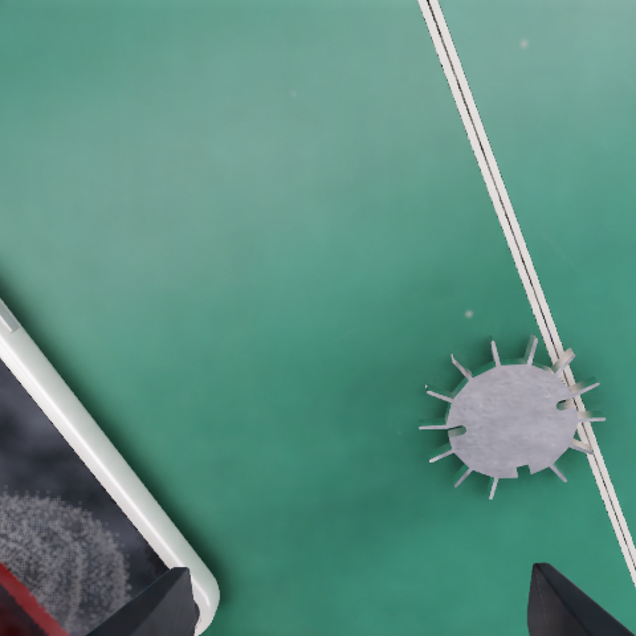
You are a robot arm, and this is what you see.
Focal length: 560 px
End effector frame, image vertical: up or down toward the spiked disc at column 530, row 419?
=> It's up.
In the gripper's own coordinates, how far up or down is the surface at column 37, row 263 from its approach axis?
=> Just 51 mm up.
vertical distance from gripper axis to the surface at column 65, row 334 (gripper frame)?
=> Nudge it 33 mm up.
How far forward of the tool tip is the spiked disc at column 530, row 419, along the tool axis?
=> About 44 mm, forward only.
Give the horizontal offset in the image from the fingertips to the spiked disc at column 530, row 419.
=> It comes to 42 mm to the right.
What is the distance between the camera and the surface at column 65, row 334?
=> Around 139 mm.
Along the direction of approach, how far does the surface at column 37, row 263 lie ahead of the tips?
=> 51 mm or so.
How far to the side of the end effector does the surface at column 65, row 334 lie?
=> From here, 74 mm to the left.
